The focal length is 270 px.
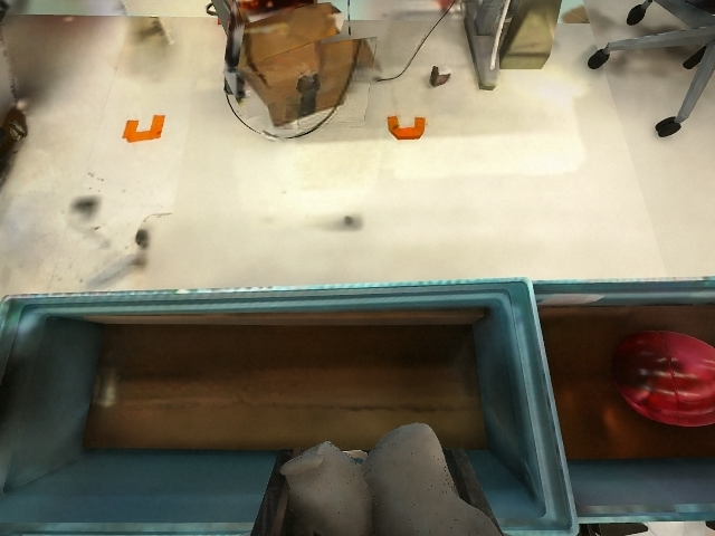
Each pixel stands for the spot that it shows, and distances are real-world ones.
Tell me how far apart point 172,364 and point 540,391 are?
0.659 ft

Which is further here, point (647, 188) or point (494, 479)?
point (647, 188)

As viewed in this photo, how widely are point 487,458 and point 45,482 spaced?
22.6 centimetres

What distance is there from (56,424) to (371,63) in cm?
141.3

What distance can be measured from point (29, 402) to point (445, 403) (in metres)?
0.22

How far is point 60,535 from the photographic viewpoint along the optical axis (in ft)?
0.36

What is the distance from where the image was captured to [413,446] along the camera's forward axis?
79mm

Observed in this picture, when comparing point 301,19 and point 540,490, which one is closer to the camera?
point 540,490

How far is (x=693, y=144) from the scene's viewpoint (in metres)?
1.06

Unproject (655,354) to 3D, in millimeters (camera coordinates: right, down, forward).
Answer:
(150, 44, 136)

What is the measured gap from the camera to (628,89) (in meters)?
1.15

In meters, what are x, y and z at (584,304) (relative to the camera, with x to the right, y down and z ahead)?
(0.130, 0.021, 0.155)

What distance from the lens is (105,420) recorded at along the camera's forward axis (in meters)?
0.16

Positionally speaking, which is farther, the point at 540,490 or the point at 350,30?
the point at 350,30

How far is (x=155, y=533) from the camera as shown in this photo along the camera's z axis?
109 millimetres

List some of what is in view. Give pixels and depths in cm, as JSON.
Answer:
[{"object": "chair", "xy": [696, 36], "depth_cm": 101.8}, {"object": "toy radish", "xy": [679, 393], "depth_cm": 12.8}]

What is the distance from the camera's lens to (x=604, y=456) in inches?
5.47

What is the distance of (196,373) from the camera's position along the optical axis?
167 millimetres
